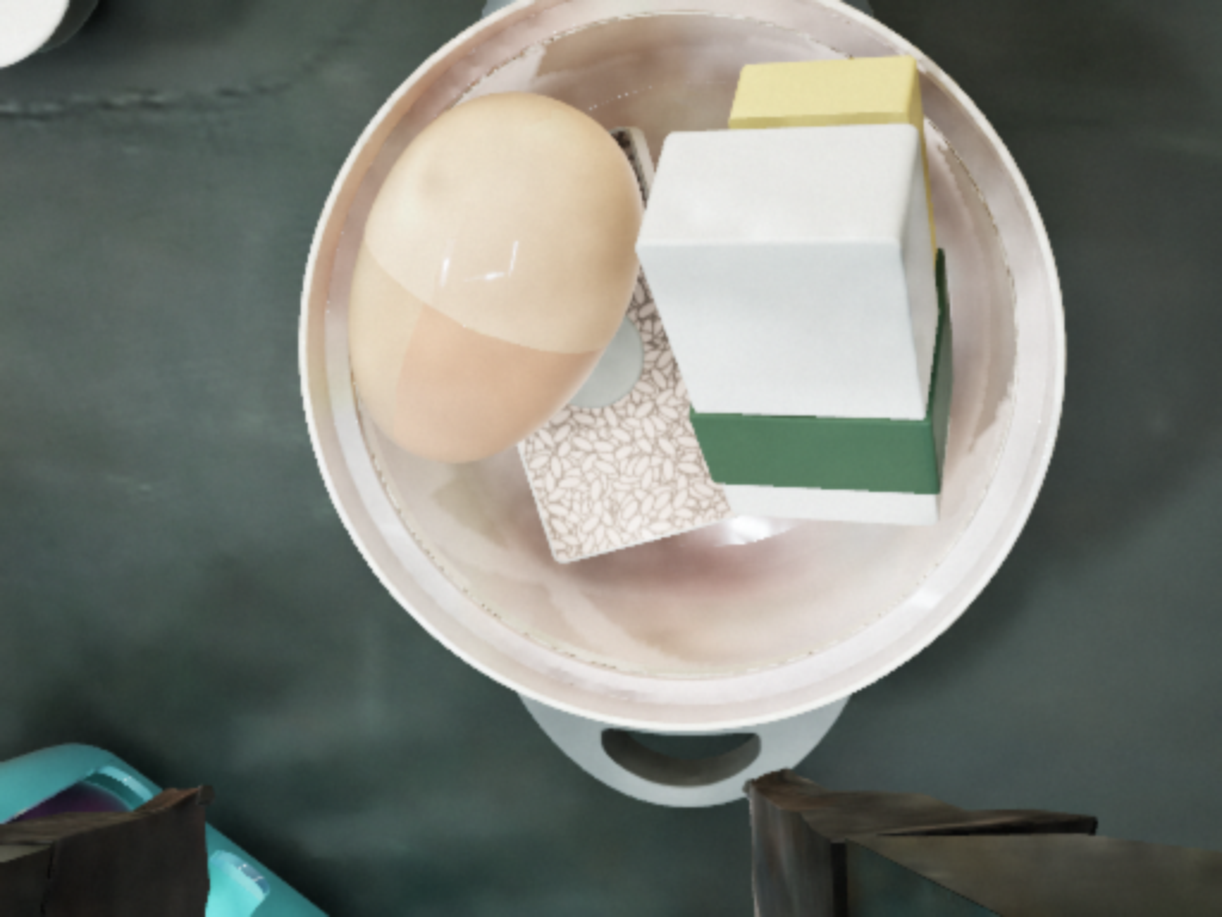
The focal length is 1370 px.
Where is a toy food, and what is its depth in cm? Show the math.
Pixel: (461, 371)
Edges: (348, 327), (551, 418)
Apparent size = sqrt((551 - 348)^2 + (418 - 327)^2) = 222 px
Physical size: about 3.4 cm
Depth = focal length * physical size / apparent size = 1370 * 3.4 / 222 = 21.0 cm
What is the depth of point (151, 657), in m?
0.29
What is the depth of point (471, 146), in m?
0.19
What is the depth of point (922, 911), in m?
0.07
